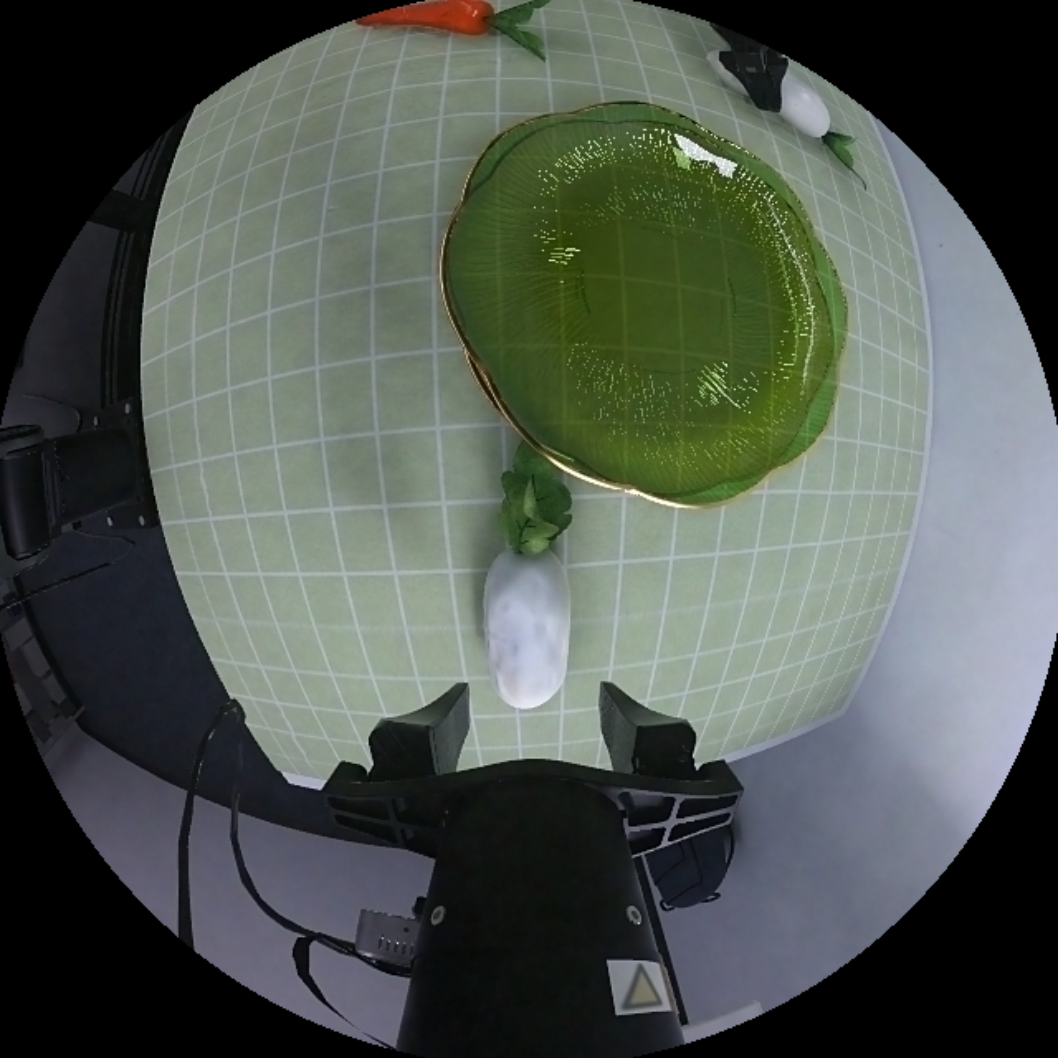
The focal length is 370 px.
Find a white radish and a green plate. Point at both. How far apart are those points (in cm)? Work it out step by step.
White radish: pixel (524, 645), depth ~ 20.4 cm
Green plate: pixel (706, 283), depth ~ 17.5 cm
Offset across the image ~ 24.4 cm
Depth offset = 20.4 - 17.5 = 2.9 cm
Straight-line distance = sqrt(offset across the image**2 + depth offset**2) = sqrt(24.4**2 + 2.9**2) = 24.6 cm
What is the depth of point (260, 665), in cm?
26.4
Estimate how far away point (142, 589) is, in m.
0.999
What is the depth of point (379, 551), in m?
0.237
